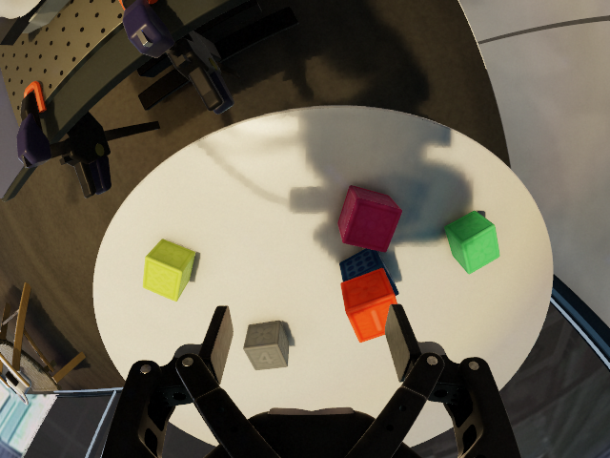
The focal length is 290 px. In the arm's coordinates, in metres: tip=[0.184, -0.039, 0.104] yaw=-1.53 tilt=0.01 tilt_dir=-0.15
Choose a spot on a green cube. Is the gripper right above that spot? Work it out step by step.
Green cube: at (482, 239)
Going straight down, the gripper lands at: (306, 195)
Error right in the picture ≈ 0.220 m
Error up in the picture ≈ -0.034 m
Picture right, in the arm's axes = (cos(yaw), sin(yaw)) = (cos(-1.53), sin(-1.53)) = (0.041, -0.999)
Picture up, in the arm's axes = (-sin(yaw), cos(yaw)) = (0.999, 0.041)
Move = error right * picture right + error up * picture up = 0.220 * (0.041, -0.999) + (-0.034) * (0.999, 0.041) = (-0.025, -0.221) m
Goal = tip + move = (0.184, -0.039) + (-0.025, -0.221) = (0.159, -0.260) m
Length of the move = sqrt((-0.025)^2 + (-0.221)^2) = 0.222 m
Lined up (within 0.02 m)? 0.222 >= 0.02, so no
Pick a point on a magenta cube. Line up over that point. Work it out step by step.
Magenta cube: at (363, 226)
Going straight down, the gripper lands at: (306, 195)
Error right in the picture ≈ 0.060 m
Error up in the picture ≈ -0.017 m
Picture right, in the arm's axes = (cos(yaw), sin(yaw)) = (cos(-1.53), sin(-1.53)) = (0.041, -0.999)
Picture up, in the arm's axes = (-sin(yaw), cos(yaw)) = (0.999, 0.041)
Move = error right * picture right + error up * picture up = 0.060 * (0.041, -0.999) + (-0.017) * (0.999, 0.041) = (-0.015, -0.061) m
Goal = tip + move = (0.184, -0.039) + (-0.015, -0.061) = (0.169, -0.100) m
Length of the move = sqrt((-0.015)^2 + (-0.061)^2) = 0.063 m
Lined up before moving (within 0.02 m)? 0.063 >= 0.02, so no
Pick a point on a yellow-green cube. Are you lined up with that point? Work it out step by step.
Yellow-green cube: at (174, 274)
Going straight down, the gripper lands at: (306, 195)
Error right in the picture ≈ -0.164 m
Error up in the picture ≈ -0.081 m
Picture right, in the arm's axes = (cos(yaw), sin(yaw)) = (cos(-1.53), sin(-1.53)) = (0.041, -0.999)
Picture up, in the arm's axes = (-sin(yaw), cos(yaw)) = (0.999, 0.041)
Move = error right * picture right + error up * picture up = -0.164 * (0.041, -0.999) + (-0.081) * (0.999, 0.041) = (-0.088, 0.161) m
Goal = tip + move = (0.184, -0.039) + (-0.088, 0.161) = (0.096, 0.122) m
Length of the move = sqrt((-0.088)^2 + 0.161^2) = 0.183 m
Lined up (within 0.02 m)? 0.183 >= 0.02, so no
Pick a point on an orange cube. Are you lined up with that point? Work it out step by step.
Orange cube: at (367, 288)
Going straight down, the gripper lands at: (306, 195)
Error right in the picture ≈ 0.065 m
Error up in the picture ≈ -0.078 m
Picture right, in the arm's axes = (cos(yaw), sin(yaw)) = (cos(-1.53), sin(-1.53)) = (0.041, -0.999)
Picture up, in the arm's axes = (-sin(yaw), cos(yaw)) = (0.999, 0.041)
Move = error right * picture right + error up * picture up = 0.065 * (0.041, -0.999) + (-0.078) * (0.999, 0.041) = (-0.075, -0.068) m
Goal = tip + move = (0.184, -0.039) + (-0.075, -0.068) = (0.109, -0.107) m
Length of the move = sqrt((-0.075)^2 + (-0.068)^2) = 0.101 m
Lined up (within 0.02 m)? 0.101 >= 0.02, so no
